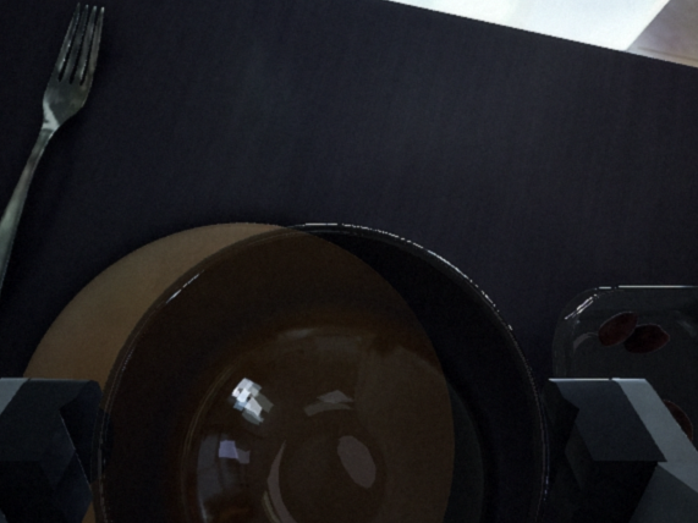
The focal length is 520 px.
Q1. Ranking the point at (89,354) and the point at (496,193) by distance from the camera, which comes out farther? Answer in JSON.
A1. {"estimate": "point at (496,193)"}

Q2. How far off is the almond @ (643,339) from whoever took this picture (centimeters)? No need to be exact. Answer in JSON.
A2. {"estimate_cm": 23}

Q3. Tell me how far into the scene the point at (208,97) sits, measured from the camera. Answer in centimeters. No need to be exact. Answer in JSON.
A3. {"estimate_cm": 26}

